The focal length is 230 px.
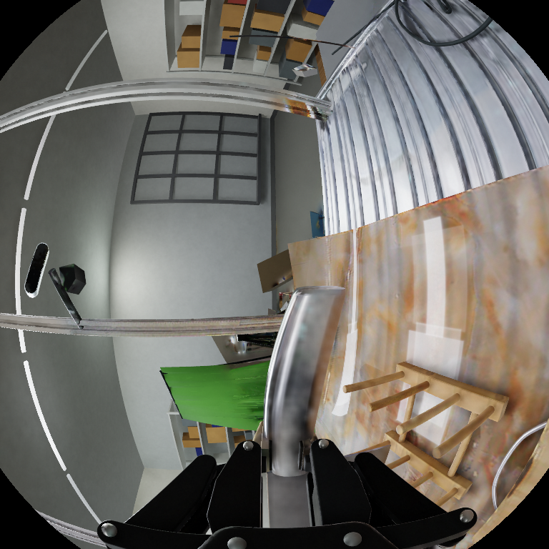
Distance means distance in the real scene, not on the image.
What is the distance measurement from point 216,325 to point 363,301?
257 mm

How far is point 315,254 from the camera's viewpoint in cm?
44.0

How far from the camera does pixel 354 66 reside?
1.023ft

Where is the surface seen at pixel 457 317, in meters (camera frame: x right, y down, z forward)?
(0.195, 0.045, 0.189)

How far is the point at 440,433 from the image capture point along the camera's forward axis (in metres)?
0.178

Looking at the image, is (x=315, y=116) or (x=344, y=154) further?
(x=315, y=116)

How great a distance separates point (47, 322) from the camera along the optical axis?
297mm

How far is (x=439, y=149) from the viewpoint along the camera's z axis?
19.5cm

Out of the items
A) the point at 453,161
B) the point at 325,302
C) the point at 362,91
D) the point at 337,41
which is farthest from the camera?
the point at 337,41

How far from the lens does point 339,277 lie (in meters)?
0.411

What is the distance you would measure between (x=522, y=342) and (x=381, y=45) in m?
0.468

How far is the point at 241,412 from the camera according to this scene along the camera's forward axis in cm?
175.4

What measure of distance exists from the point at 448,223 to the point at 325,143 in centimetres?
37.3

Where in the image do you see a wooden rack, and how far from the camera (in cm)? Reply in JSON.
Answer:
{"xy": [462, 398], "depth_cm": 15.3}

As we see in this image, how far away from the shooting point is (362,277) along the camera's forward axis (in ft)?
1.198

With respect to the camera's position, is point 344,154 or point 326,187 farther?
point 326,187

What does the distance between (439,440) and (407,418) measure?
0.057m

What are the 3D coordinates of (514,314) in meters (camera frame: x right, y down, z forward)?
(0.212, 0.035, 0.123)
